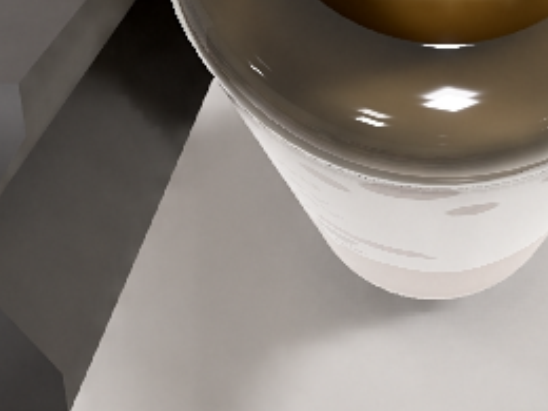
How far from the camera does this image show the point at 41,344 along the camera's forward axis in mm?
65

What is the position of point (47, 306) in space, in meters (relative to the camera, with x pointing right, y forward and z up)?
(-0.012, 0.067, -0.005)

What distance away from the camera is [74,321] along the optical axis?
0.226 ft

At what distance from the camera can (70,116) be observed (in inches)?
3.14

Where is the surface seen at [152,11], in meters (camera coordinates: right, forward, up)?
(-0.010, 0.100, 0.016)

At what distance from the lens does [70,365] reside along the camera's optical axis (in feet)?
0.220

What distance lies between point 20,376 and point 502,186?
1.46 inches

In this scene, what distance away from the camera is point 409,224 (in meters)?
0.105

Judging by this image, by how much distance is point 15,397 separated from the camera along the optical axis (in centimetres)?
6.7

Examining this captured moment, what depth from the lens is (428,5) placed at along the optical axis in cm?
6.9

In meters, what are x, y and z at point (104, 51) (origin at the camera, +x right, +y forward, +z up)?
(-0.012, 0.089, 0.011)

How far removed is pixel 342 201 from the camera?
0.103 m

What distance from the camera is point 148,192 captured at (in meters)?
0.084

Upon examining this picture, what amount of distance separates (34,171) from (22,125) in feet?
0.047

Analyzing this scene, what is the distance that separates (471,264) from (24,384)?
3.23 inches
